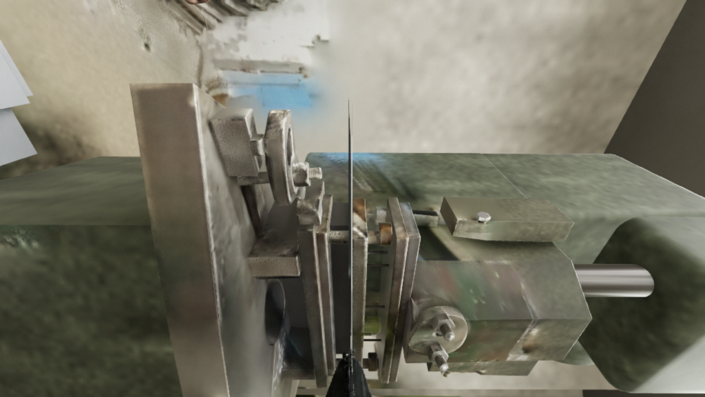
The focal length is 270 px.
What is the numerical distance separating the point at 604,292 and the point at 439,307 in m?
0.428

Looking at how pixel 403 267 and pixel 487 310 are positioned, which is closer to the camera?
pixel 403 267

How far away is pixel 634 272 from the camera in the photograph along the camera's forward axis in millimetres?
613

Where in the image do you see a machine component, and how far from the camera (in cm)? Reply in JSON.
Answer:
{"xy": [533, 285], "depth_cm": 52.9}

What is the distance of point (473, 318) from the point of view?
50.1 cm

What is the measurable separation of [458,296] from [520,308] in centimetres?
11.9

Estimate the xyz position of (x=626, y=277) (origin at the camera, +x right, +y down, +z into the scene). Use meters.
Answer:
(0.623, 0.179, 0.607)

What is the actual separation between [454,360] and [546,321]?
19.6 centimetres

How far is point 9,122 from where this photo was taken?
0.174 meters

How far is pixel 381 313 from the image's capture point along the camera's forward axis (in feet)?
2.125

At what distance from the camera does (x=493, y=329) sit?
51.5cm

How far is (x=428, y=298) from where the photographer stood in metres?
0.516

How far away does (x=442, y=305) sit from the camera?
51.0cm

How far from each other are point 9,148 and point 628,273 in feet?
3.229

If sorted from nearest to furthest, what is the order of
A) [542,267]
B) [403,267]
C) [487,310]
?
[403,267] < [487,310] < [542,267]

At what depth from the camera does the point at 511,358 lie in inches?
22.26

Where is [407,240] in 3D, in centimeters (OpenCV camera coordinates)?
(9.1, 6.9, 43.7)

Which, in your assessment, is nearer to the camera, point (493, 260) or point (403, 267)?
point (403, 267)
